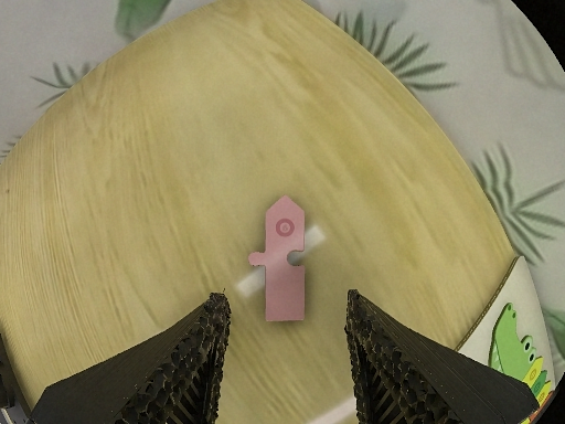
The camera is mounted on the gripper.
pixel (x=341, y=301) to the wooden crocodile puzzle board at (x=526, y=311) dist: 6.2 in
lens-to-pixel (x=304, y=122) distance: 6.3 in
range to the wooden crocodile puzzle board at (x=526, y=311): 4.4 in
